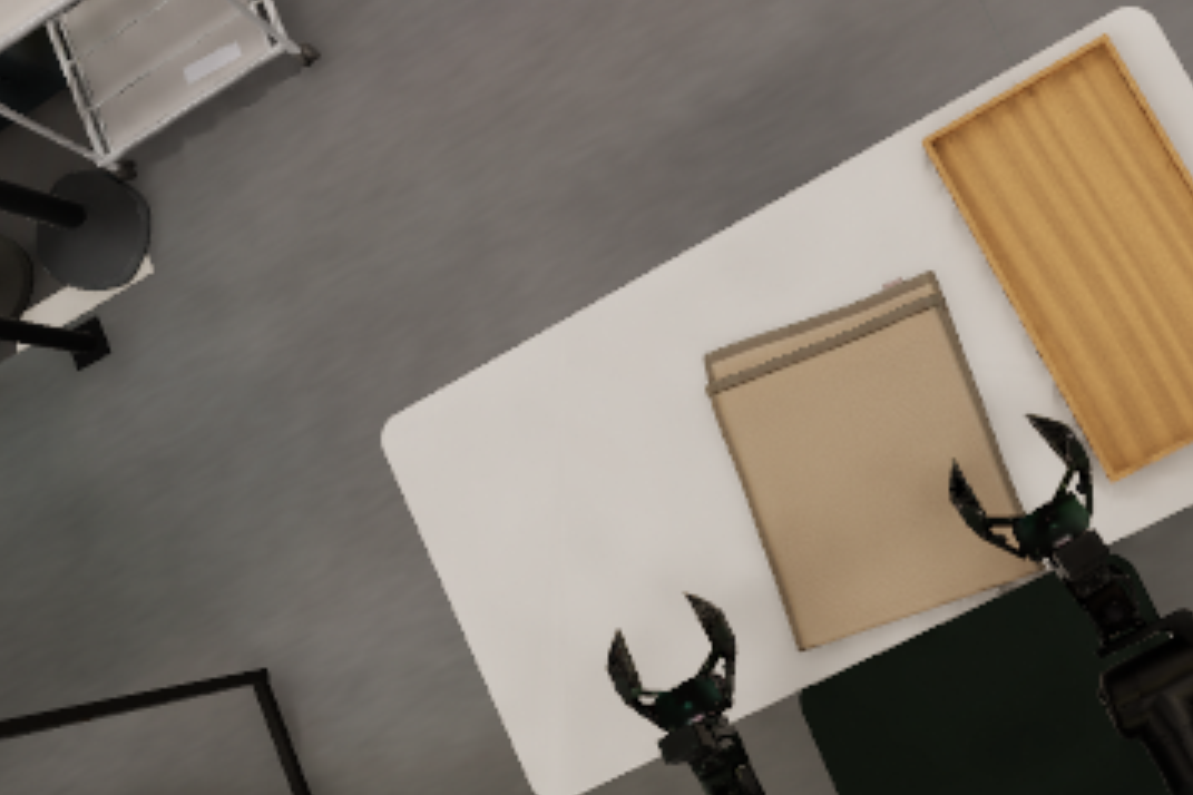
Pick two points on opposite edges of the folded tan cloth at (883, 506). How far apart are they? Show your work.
Actual size: about 40.8 cm
Edge pixels: (815, 317), (922, 611)
Size in pixels = sqrt((922 - 815)^2 + (611 - 317)^2) = 313 px
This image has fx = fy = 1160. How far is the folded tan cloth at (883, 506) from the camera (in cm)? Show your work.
Depth = focal length * actual size / size in pixels = 1160 * 40.8 / 313 = 151.2 cm
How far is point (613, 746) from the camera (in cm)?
158.4
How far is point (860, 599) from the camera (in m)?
1.506
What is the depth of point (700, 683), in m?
1.368
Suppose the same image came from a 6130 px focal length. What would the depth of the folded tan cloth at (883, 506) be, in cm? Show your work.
Depth = focal length * actual size / size in pixels = 6130 * 40.8 / 313 = 799.1 cm
